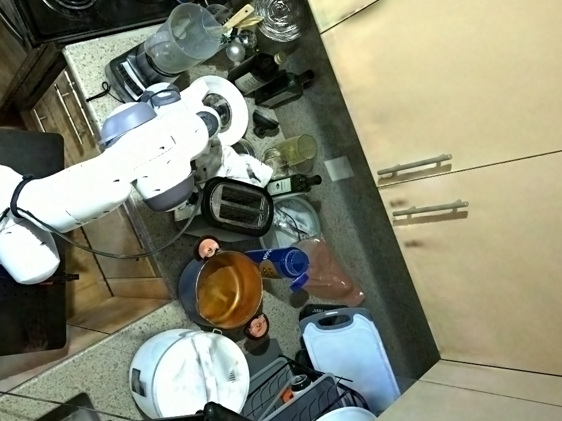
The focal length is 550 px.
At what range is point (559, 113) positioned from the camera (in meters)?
0.952

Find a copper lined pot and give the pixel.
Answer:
(224, 297)

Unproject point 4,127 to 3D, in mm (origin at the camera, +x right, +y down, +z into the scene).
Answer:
(-1093, -327, 2165)

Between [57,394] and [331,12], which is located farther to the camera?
[57,394]

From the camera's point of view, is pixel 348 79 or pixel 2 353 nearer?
pixel 348 79

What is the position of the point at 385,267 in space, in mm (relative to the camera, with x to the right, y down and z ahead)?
(342, 188, 1813)

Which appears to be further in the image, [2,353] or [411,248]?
[2,353]

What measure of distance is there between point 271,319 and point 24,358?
80.4cm

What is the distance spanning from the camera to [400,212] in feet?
4.148

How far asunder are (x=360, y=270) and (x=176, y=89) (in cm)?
90.6

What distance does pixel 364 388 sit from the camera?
1675 mm

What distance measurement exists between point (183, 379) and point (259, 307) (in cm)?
48.5

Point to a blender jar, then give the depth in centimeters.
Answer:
[198, 36], 148.5 centimeters

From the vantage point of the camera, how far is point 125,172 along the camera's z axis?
100.2cm

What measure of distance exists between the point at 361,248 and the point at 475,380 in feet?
2.224

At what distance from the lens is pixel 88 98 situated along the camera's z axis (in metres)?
1.552

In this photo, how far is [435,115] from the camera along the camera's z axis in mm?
1136

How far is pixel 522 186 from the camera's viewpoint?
3.457 feet

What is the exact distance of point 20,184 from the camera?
1046mm
